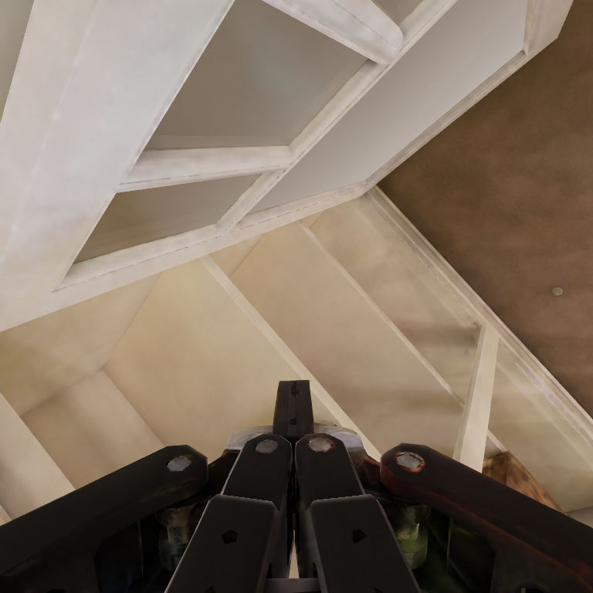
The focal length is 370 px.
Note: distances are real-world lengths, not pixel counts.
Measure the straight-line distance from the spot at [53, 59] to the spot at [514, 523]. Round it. ~19 centimetres
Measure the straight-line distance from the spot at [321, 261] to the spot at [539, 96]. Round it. ~60 centimetres
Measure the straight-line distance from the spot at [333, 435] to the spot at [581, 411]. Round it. ~119 centimetres
